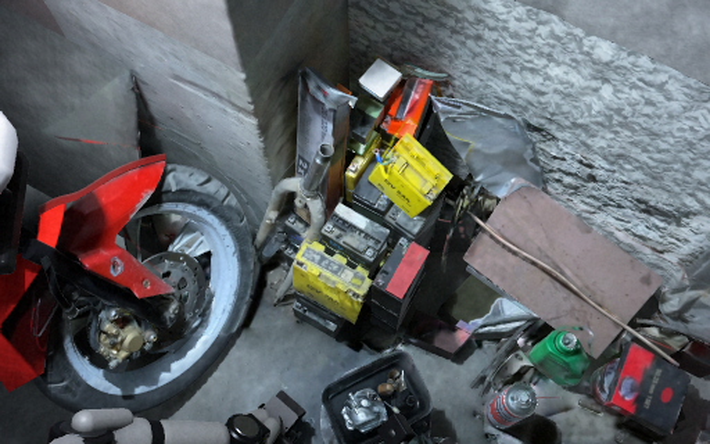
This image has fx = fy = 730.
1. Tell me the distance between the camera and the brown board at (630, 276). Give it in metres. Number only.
1.41
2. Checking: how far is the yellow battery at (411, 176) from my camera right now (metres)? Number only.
1.25
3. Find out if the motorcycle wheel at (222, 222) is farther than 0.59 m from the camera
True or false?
True.
